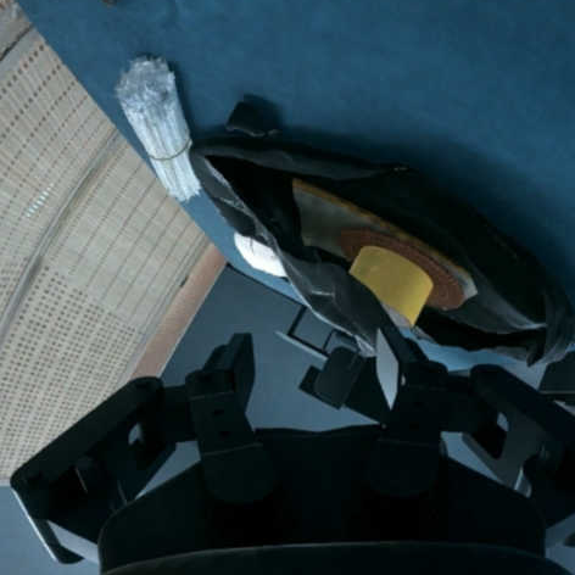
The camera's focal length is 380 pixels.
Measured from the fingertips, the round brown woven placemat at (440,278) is 241 millimetres away.
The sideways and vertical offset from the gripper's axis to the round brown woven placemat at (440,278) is 126 millimetres right and 12 millimetres down.
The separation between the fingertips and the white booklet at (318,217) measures 275 millimetres.
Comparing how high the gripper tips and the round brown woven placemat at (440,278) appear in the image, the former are lower.
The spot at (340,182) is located 214 millimetres from the end effector's fingertips.
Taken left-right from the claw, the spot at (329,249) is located 24 millimetres right.
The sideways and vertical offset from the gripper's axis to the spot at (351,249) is 46 millimetres right and 4 millimetres up.
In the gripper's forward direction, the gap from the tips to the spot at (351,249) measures 280 millimetres.
